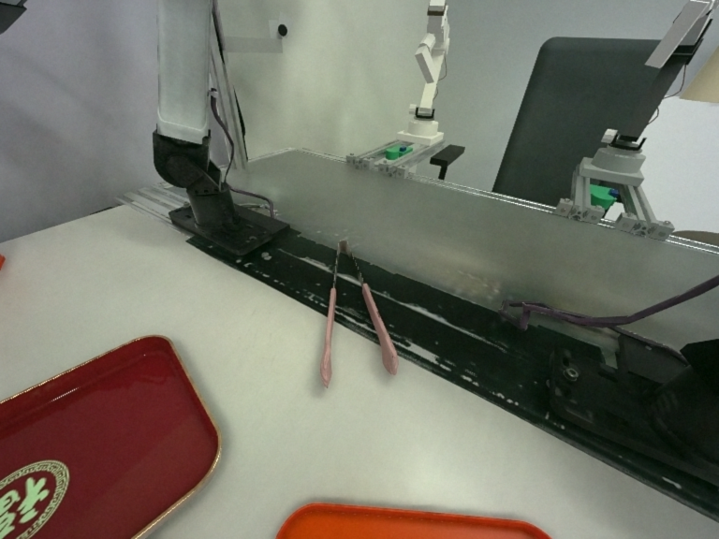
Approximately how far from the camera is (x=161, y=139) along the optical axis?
36.4 centimetres

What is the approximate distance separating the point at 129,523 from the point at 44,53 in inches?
26.42

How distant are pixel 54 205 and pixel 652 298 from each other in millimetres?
985

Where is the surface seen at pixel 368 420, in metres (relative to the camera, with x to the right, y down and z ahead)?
(0.008, 0.134, 0.248)

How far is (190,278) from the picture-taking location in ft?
1.281

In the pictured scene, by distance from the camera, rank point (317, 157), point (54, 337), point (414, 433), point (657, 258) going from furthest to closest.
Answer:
point (317, 157) → point (657, 258) → point (54, 337) → point (414, 433)

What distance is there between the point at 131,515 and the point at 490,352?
0.329m

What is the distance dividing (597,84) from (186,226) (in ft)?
4.489

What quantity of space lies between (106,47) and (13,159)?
0.251 metres

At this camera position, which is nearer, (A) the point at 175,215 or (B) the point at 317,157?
(A) the point at 175,215

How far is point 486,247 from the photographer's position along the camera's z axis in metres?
0.491

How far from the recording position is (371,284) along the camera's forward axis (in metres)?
0.390

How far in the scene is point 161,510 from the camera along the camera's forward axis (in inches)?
7.57

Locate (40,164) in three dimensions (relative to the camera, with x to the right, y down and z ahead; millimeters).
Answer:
(-541, -179, 476)

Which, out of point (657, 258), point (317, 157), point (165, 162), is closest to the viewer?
point (165, 162)

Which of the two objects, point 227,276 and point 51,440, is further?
point 227,276

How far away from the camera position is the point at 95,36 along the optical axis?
0.490 m

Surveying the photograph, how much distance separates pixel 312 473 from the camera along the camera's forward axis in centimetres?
21.6

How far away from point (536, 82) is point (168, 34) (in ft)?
3.971

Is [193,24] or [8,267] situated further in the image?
[8,267]

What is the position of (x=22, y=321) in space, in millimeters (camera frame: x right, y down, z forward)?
(-385, 59, 320)

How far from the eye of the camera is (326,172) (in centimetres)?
77.5

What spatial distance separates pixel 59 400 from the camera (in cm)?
24.8
